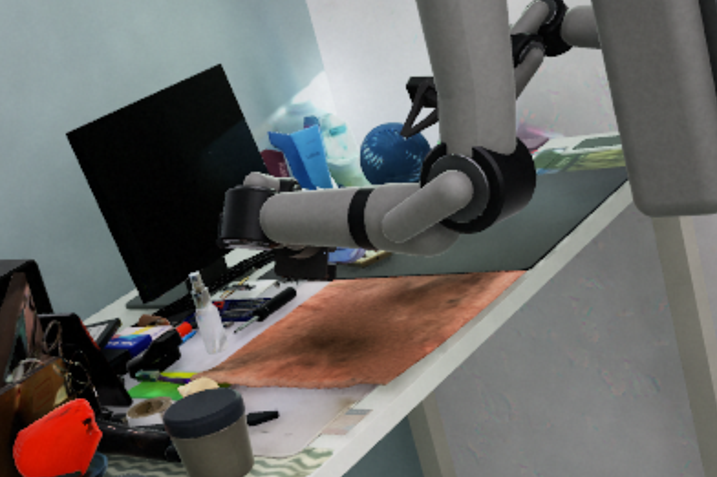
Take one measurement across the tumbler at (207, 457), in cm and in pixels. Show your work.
Real size ≈ 6.9 cm
Edges: (184, 465), (250, 444)
Size in pixels = √((250 - 184)² + (465 - 444)²) = 69 px
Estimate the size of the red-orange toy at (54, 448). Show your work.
Real size ≈ 9.5 cm
Edges: (17, 467), (97, 427)
Size in pixels = √((97 - 17)² + (467 - 427)²) = 89 px
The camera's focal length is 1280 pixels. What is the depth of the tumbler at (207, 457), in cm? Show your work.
Distance = focal length · real size / size in pixels = 1280 · 6.9 / 69 = 128.0 cm
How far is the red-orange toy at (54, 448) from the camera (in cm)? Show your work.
Distance = focal length · real size / size in pixels = 1280 · 9.5 / 89 = 136.6 cm
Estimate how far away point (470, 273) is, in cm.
164.2
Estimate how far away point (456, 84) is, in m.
1.121
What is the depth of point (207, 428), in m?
1.246
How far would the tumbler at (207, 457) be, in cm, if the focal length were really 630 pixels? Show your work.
Distance = focal length · real size / size in pixels = 630 · 6.9 / 69 = 63.0 cm
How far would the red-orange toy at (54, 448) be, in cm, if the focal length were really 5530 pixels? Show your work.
Distance = focal length · real size / size in pixels = 5530 · 9.5 / 89 = 590.3 cm
